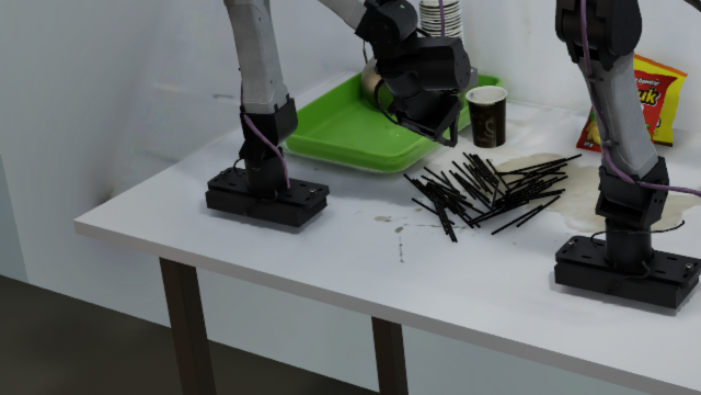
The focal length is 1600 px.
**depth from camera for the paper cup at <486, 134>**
around 2.68 m

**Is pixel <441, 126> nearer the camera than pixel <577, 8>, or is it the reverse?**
pixel <577, 8>

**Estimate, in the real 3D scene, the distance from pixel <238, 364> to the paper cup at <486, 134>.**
around 1.11 m

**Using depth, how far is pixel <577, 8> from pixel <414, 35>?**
around 0.38 m

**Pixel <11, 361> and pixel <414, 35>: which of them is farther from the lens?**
pixel <11, 361>

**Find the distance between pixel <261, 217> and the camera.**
around 2.50 m

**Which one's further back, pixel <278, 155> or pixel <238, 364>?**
pixel <238, 364>

